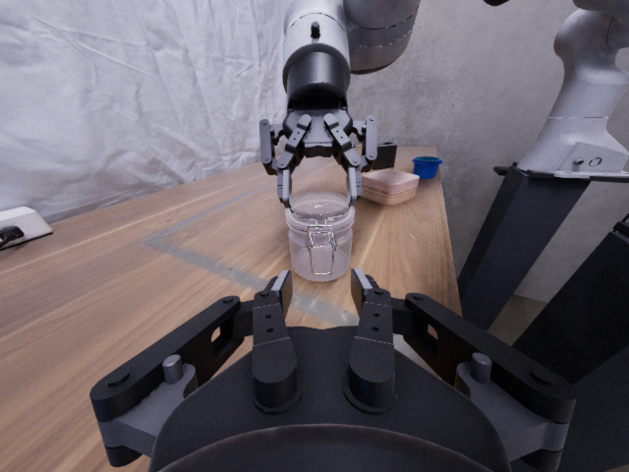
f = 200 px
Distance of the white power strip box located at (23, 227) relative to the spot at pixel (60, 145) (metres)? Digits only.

0.170

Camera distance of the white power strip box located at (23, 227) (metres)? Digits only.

0.341

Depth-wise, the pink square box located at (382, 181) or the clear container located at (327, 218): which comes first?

clear container

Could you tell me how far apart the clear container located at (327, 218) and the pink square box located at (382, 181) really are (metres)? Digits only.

0.271

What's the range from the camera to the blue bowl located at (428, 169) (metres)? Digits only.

0.575

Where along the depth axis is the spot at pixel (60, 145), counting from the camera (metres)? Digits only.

0.387

